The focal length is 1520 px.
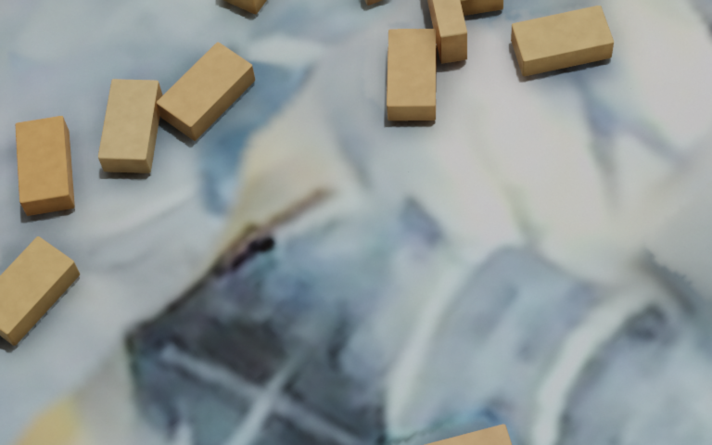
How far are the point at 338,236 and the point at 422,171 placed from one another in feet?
0.075

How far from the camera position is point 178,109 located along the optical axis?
0.319m

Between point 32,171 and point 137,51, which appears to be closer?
point 32,171

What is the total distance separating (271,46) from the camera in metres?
0.333

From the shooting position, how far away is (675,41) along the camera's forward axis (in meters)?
0.328

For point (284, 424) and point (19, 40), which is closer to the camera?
point (284, 424)

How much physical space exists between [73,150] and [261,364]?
0.065 meters

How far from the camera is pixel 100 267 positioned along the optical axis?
0.310m

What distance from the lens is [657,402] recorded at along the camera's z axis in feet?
0.947

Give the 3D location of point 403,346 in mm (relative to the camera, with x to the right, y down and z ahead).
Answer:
(9, 24, 297)

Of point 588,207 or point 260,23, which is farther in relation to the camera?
point 260,23

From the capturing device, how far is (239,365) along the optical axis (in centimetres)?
29.7

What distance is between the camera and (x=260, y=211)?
314mm

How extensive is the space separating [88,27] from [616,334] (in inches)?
5.32

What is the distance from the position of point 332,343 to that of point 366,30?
0.247ft

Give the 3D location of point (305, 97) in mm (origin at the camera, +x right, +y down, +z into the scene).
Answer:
(-11, -27, 326)

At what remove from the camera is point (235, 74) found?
323 millimetres
